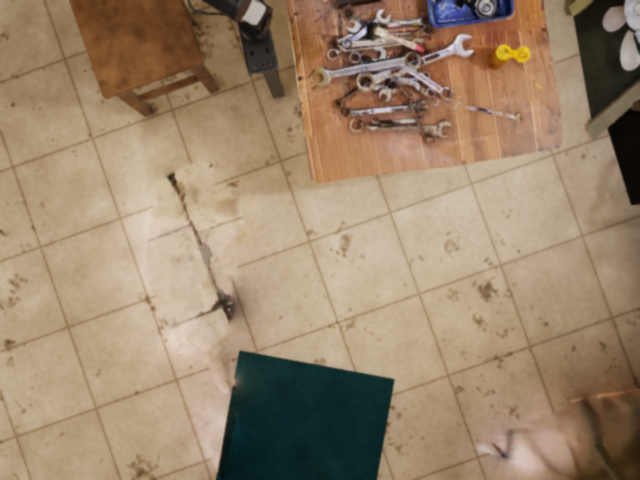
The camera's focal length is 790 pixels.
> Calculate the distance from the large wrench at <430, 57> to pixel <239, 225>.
It comes to 1.03 meters.
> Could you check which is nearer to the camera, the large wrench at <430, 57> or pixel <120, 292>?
the large wrench at <430, 57>
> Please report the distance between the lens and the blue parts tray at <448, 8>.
It's roughly 2.03 meters from the lens.
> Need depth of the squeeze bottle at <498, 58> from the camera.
The depth is 1.94 meters.
